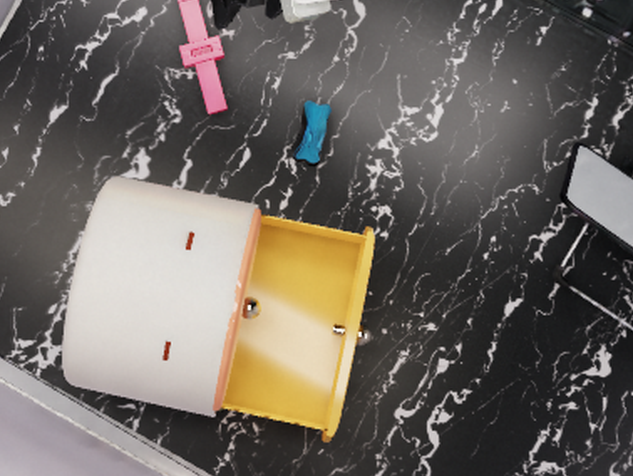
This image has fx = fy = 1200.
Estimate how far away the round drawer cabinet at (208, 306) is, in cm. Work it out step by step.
Real size ≈ 33.7 cm
Edges: (72, 278), (369, 339)
Size in the image = √((369 − 72)² + (339 − 278)²) = 303 px
Distance from the camera = focal length × real size ÷ size in the image = 1200 × 33.7 ÷ 303 = 133.5 cm
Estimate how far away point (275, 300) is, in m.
1.37
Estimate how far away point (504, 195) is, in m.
1.46
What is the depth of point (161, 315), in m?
1.23
